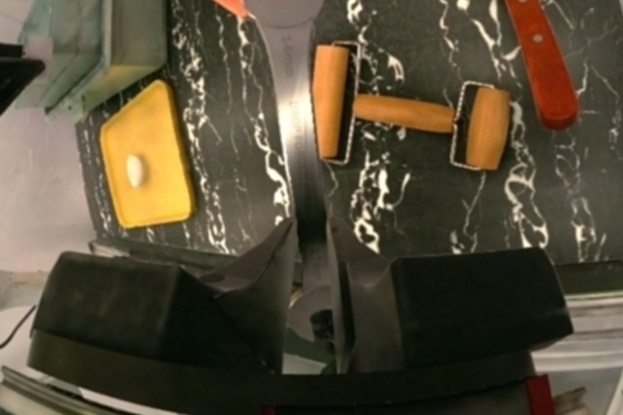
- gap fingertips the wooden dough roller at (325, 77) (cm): 19.1
